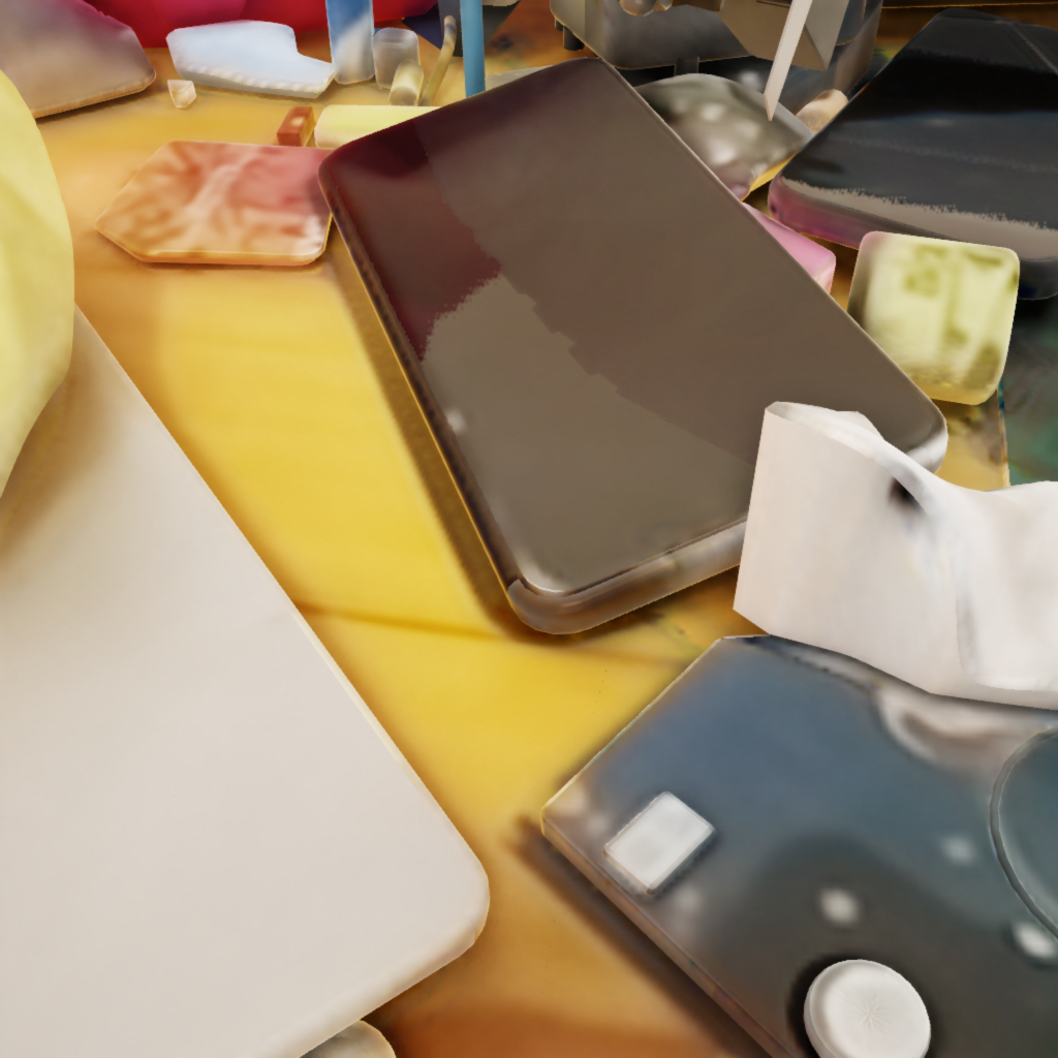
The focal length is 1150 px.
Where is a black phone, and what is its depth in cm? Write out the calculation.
Location: (587, 338)
Endpoints: (420, 410), (779, 243)
Size in pixels = sqrt((779 - 420)**2 + (410 - 243)**2) = 396 px
True size ~ 7.9 cm
Depth = focal length * true size / size in pixels = 1150 * 7.9 / 396 = 22.9 cm
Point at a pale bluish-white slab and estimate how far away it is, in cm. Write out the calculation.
Location: (271, 45)
Endpoints: (168, 45), (335, 66)
Size in pixels = sqrt((335 - 168)**2 + (66 - 45)**2) = 168 px
True size ~ 5.3 cm
Depth = focal length * true size / size in pixels = 1150 * 5.3 / 168 = 36.3 cm
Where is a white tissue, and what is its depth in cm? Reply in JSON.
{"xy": [909, 545], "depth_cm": 15.6}
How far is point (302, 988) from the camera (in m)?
0.125
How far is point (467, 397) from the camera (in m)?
0.221
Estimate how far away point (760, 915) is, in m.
0.150
